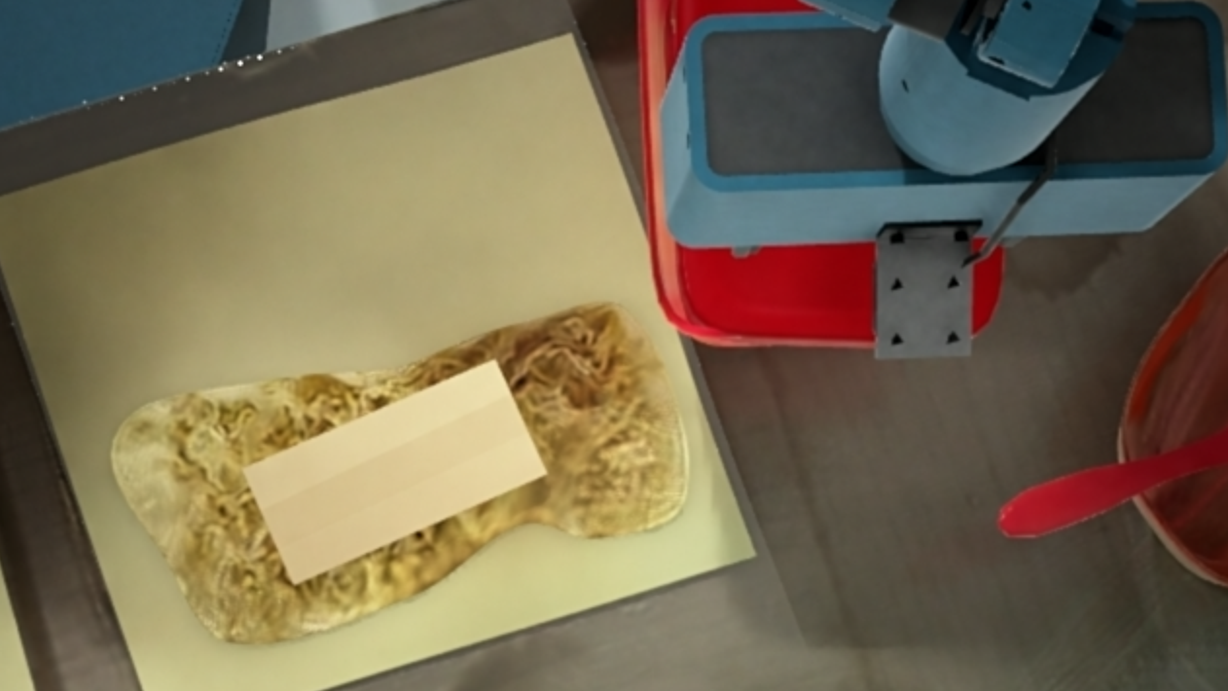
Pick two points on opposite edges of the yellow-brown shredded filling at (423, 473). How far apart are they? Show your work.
Real size ≈ 20.2 cm
Edge pixels: (150, 536), (680, 414)
Size in pixels = √((680 - 150)² + (536 - 414)²) = 544 px
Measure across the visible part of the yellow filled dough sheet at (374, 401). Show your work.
Real size ≈ 21.1 cm
Edge pixels: (283, 113), (453, 650)
Size in pixels = √((453 - 283)² + (650 - 113)²) = 563 px
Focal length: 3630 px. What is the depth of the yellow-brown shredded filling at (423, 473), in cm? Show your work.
Depth = focal length · real size / size in pixels = 3630 · 20.2 / 544 = 134.8 cm
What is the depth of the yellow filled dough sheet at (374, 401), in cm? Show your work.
Depth = focal length · real size / size in pixels = 3630 · 21.1 / 563 = 136.0 cm
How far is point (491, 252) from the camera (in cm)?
136.7
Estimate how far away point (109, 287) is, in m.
1.351
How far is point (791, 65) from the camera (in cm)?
94.4
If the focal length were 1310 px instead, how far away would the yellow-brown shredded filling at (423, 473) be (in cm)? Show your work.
Depth = focal length · real size / size in pixels = 1310 · 20.2 / 544 = 48.6 cm
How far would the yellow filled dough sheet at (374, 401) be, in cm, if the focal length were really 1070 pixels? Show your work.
Depth = focal length · real size / size in pixels = 1070 · 21.1 / 563 = 40.1 cm
